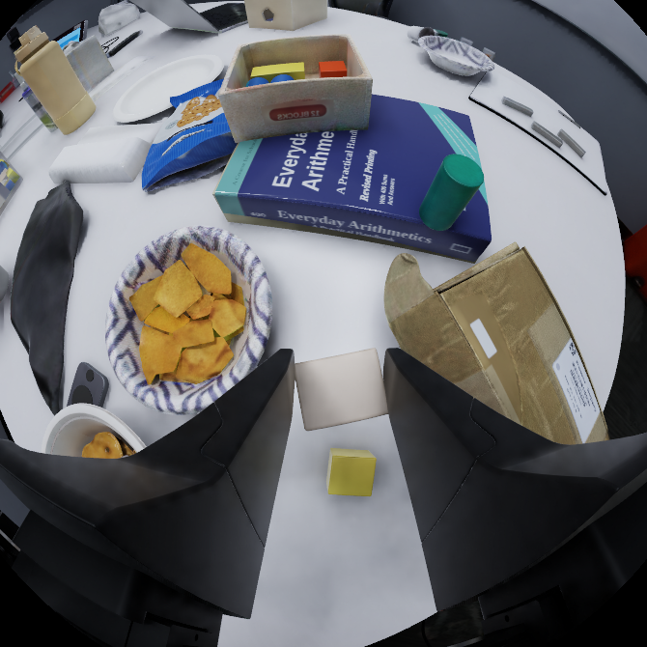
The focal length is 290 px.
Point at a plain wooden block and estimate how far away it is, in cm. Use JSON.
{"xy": [360, 388], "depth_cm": 8.4}
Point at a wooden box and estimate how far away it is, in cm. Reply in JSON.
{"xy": [306, 104], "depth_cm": 21.3}
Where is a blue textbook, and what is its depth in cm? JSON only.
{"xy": [341, 174], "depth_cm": 22.6}
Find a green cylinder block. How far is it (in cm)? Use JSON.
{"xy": [464, 174], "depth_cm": 15.8}
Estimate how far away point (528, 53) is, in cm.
81.4
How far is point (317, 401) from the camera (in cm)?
8.3
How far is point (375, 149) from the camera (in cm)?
23.7
